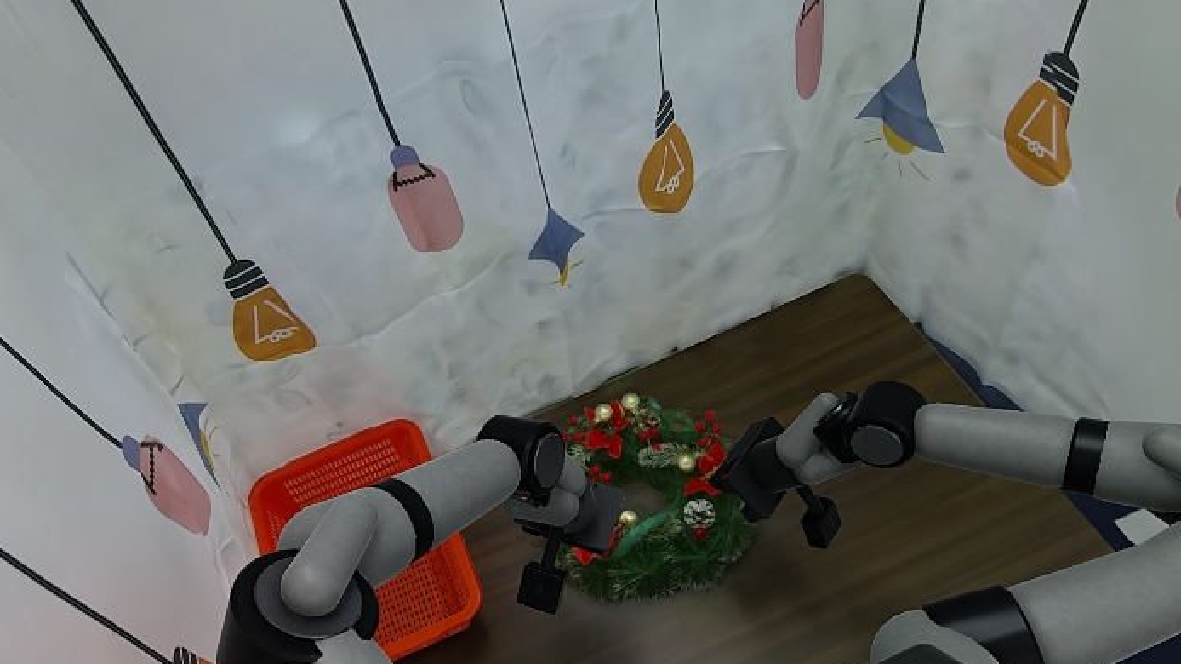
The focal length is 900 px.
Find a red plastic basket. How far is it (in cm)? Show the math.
Location: (285, 503)
Endpoints: (253, 522), (418, 426)
Size in pixels = sqrt((418 - 253)**2 + (522 - 426)**2) = 191 px
Physical size ~ 26.0 cm
Distance = focal length * physical size / size in pixels = 900 * 26.0 / 191 = 122.5 cm
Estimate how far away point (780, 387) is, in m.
1.31
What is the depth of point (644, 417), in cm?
124.3
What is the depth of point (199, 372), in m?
1.08
